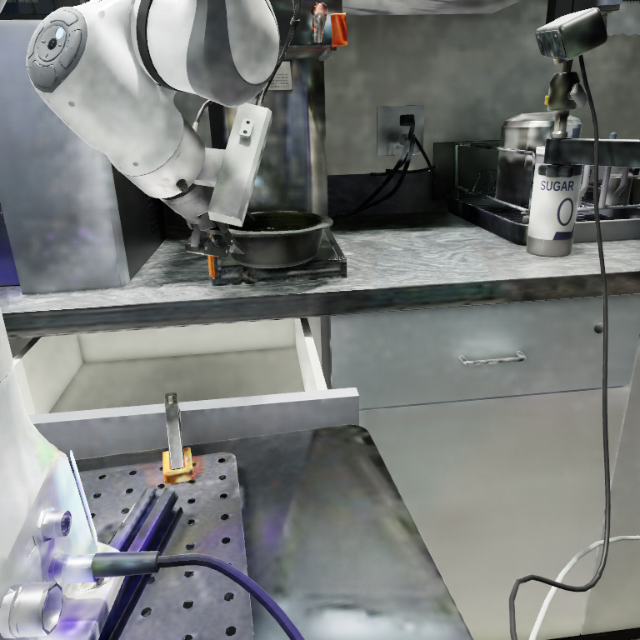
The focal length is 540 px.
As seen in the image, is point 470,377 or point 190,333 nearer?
point 470,377

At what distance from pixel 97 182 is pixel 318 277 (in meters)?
0.352

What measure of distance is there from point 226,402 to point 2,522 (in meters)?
0.326

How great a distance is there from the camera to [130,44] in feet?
1.590

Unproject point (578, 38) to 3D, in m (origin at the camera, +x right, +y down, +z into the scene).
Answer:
(0.214, -0.233, 0.444)

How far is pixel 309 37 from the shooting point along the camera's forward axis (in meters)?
0.718

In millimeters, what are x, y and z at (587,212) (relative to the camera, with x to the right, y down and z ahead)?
(610, -244, 1222)

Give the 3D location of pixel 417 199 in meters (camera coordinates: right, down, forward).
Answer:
(0.248, -0.308, 1.372)

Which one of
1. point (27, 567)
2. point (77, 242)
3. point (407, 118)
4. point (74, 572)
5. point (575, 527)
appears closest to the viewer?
point (27, 567)

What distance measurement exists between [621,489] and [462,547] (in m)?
0.317

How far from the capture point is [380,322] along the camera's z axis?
82.6cm

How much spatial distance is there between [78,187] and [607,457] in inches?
29.00

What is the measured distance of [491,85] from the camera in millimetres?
1316

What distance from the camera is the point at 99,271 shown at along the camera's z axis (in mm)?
819

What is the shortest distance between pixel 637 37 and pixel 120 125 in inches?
54.08

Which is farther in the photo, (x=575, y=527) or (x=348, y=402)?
(x=575, y=527)

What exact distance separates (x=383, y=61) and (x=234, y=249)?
0.784 meters

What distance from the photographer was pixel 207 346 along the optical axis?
104.1cm

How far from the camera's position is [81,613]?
0.295 m

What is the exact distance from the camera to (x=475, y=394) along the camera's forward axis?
893 mm

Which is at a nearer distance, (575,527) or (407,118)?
(575,527)

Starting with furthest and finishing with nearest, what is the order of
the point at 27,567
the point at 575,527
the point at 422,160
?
the point at 422,160, the point at 575,527, the point at 27,567

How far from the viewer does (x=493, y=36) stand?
1.277m
